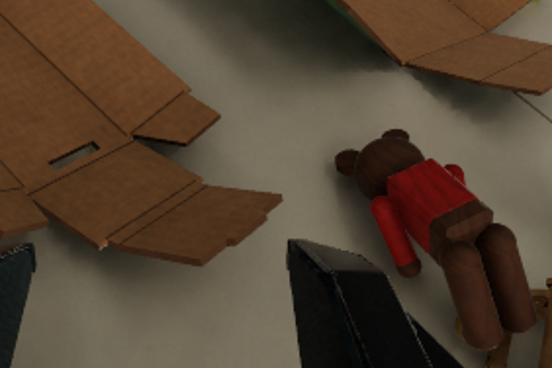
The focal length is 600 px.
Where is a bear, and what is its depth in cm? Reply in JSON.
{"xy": [480, 304], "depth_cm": 20.8}
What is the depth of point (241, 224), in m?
0.175
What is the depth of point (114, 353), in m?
0.174
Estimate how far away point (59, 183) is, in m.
0.204
